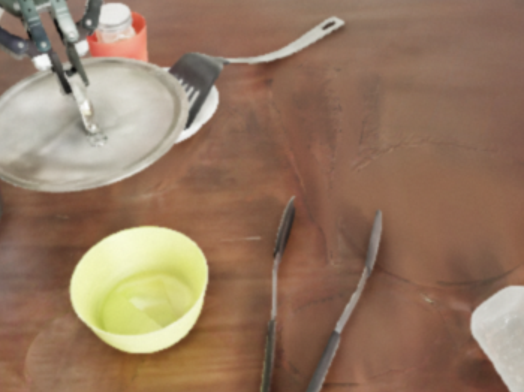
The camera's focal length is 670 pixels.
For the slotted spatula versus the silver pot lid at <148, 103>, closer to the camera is the silver pot lid.
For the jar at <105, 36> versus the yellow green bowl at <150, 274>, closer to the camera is the yellow green bowl.
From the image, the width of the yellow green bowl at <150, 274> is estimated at 0.117 meters.
